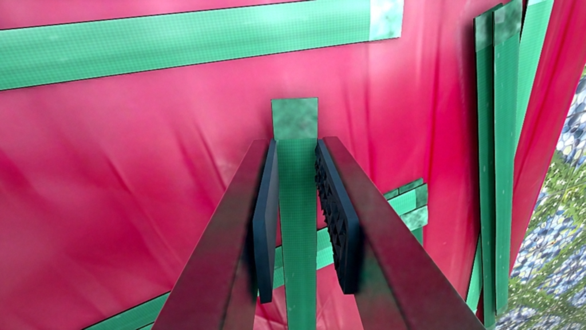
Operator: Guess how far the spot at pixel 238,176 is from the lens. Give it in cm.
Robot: I'd estimate 6.2cm.
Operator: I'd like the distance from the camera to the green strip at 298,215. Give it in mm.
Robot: I'd estimate 103mm.
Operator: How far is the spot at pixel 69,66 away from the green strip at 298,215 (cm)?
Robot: Around 9.2cm, point to point.
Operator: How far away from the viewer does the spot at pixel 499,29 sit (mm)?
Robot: Estimated at 102mm.
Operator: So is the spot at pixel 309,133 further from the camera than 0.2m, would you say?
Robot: No
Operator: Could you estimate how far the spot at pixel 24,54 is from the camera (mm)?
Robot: 73mm from the camera.
